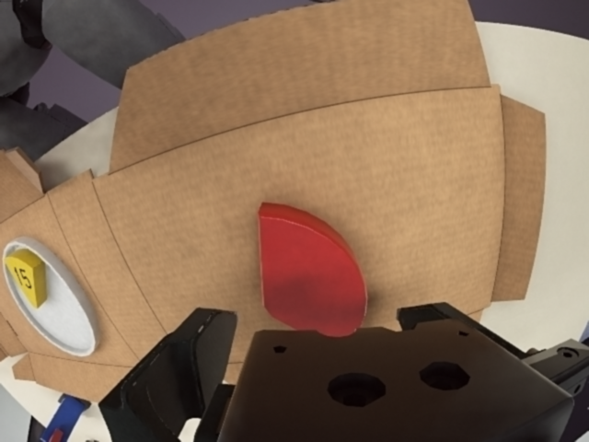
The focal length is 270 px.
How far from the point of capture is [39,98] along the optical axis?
0.75m

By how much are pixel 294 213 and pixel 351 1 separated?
3.51 inches

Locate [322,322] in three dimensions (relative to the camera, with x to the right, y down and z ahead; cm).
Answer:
(1.4, 5.2, 13.2)

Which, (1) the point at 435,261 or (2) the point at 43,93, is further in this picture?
(2) the point at 43,93

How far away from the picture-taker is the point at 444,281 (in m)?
0.14

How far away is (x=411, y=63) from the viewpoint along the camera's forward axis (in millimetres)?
93

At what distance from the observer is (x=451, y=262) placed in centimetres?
13.7

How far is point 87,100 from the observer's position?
2.549 ft

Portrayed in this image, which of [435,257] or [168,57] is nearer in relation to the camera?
[168,57]

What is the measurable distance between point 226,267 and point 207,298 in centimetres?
2.6

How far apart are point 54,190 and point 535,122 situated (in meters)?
0.27

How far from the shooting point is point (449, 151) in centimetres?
11.4

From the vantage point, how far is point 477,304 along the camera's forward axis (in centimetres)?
15.0

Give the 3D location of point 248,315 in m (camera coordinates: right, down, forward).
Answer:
(-0.027, 0.055, 0.151)

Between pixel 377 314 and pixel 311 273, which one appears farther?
pixel 377 314

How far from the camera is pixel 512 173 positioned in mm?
113

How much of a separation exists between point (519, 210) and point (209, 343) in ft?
0.54
